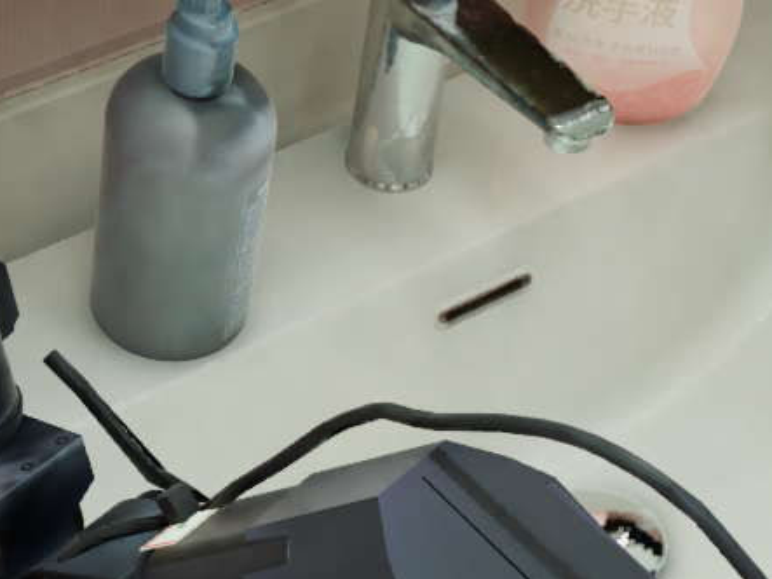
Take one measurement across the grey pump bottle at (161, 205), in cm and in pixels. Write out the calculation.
True size ≈ 7.2 cm
Opposite edges: (97, 197), (262, 219)
Size in the image = √((262 - 97)² + (219 - 197)²) = 166 px
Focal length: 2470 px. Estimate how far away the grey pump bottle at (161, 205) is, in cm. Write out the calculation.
Depth = focal length × true size / size in the image = 2470 × 7.2 / 166 = 107.1 cm
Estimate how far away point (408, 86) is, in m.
1.160
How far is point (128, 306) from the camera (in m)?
1.089
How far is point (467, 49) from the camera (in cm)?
110.0
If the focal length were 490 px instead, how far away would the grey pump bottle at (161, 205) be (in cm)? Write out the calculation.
Depth = focal length × true size / size in the image = 490 × 7.2 / 166 = 21.3 cm
